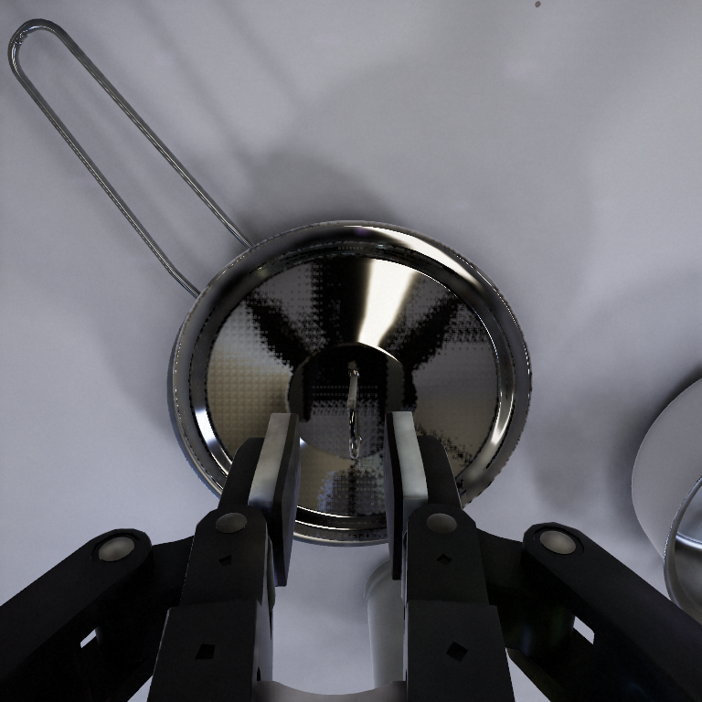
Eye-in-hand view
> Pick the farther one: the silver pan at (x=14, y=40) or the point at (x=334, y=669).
the point at (x=334, y=669)
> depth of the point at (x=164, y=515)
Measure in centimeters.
20.6cm
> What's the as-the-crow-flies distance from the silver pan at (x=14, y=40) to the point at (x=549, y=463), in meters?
0.194m
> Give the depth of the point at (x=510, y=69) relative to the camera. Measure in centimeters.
14.6cm
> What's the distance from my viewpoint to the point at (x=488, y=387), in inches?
6.0in
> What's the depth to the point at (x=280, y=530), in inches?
4.2in
